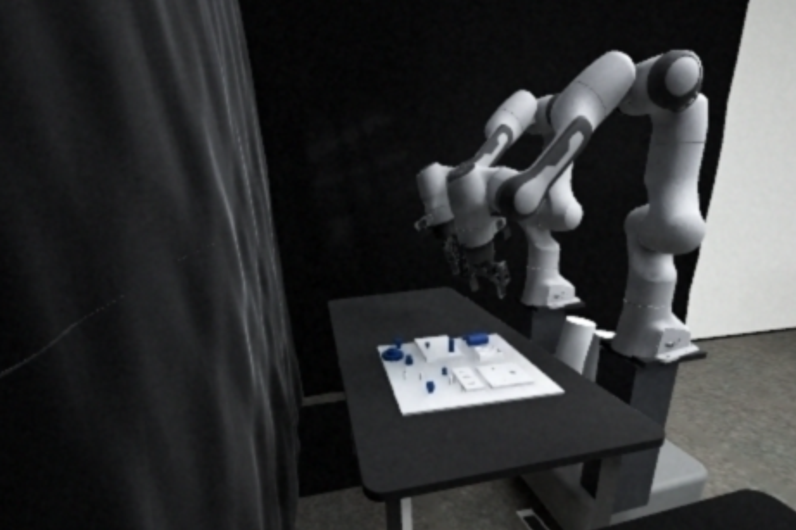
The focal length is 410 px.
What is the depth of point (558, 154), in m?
0.857
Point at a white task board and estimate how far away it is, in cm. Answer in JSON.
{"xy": [520, 380], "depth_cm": 97.6}
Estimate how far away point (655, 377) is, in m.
1.098
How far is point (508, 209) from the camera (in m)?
0.879
